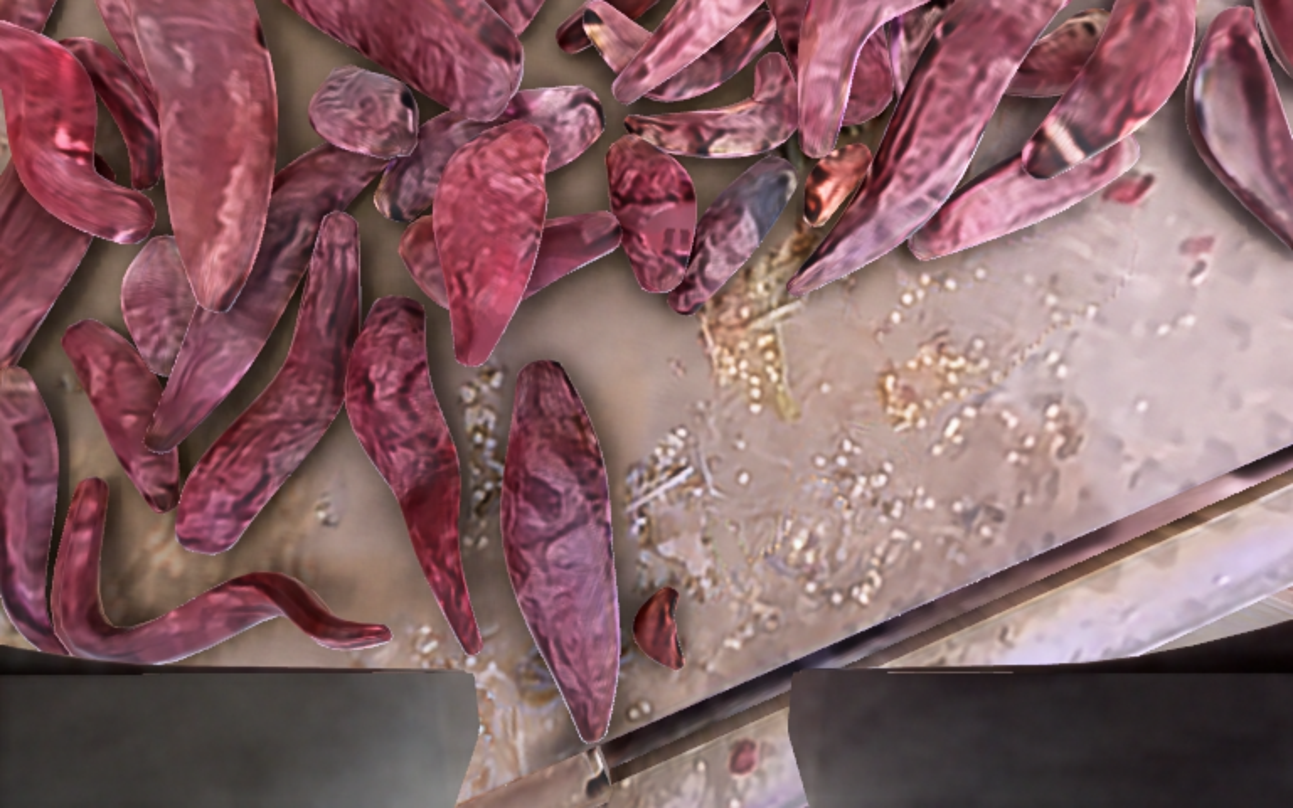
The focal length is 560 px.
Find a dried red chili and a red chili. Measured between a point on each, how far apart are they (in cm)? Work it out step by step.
Dried red chili: at (305, 372), depth ≈ 19.3 cm
Red chili: at (490, 231), depth ≈ 17.6 cm
Difference in the image plane ≈ 8.1 cm
Depth difference = 19.3 - 17.6 = 1.7 cm
Straight-line distance = sqrt(difference in the image plane^2 + depth difference^2) = sqrt(8.1^2 + 1.7^2) = 8.3 cm
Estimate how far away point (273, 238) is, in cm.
19.1
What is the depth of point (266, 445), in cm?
18.8
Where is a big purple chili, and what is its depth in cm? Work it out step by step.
Location: (574, 542)
Edge pixels: (542, 360), (572, 720)
Span in the image = sqrt((572 - 542)^2 + (720 - 360)^2) = 361 px
Physical span ≈ 12.3 cm
Distance from the camera = focal length * physical span / span in the image = 560 * 12.3 / 361 = 19.1 cm
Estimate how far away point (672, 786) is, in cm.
21.1
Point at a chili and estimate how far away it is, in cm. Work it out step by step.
Location: (906, 175)
Edge pixels: (889, 123), (966, 169)
Span in the image = sqrt((966 - 889)^2 + (169 - 123)^2) = 90 px
Physical span ≈ 3.0 cm
Distance from the camera = focal length * physical span / span in the image = 560 * 3.0 / 90 = 18.7 cm
